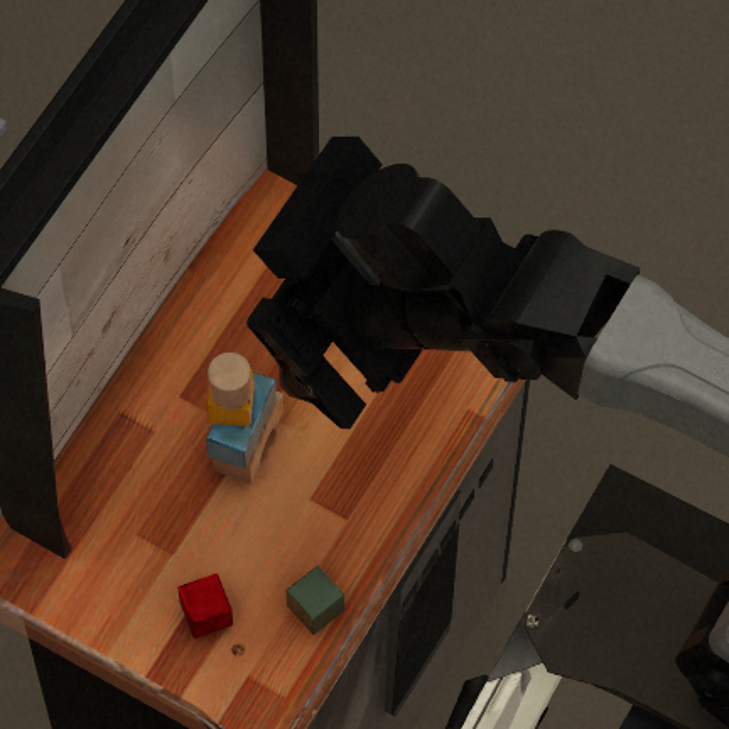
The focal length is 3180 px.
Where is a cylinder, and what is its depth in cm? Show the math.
Pixel: (233, 372)
Edges: (227, 352), (232, 409)
Size in pixels = √((232 − 227)² + (409 − 352)²) = 57 px
Real size ≈ 4.0 cm
Distance from the camera = focal length × real size ÷ size in pixels = 3180 × 4.0 ÷ 57 = 223.2 cm
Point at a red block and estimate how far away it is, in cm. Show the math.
Pixel: (210, 610)
Edges: (196, 580), (215, 631)
Size in pixels = √((215 − 196)² + (631 − 580)²) = 54 px
Real size ≈ 3.8 cm
Distance from the camera = focal length × real size ÷ size in pixels = 3180 × 3.8 ÷ 54 = 223.8 cm
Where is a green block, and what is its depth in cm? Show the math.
Pixel: (307, 593)
Edges: (298, 579), (331, 620)
Size in pixels = √((331 − 298)² + (620 − 579)²) = 53 px
Real size ≈ 3.8 cm
Distance from the camera = focal length × real size ÷ size in pixels = 3180 × 3.8 ÷ 53 = 228.0 cm
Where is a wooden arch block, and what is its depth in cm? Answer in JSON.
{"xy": [255, 456], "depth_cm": 220.2}
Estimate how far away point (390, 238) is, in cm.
180.4
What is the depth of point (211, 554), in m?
2.199
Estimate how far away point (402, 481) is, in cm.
222.7
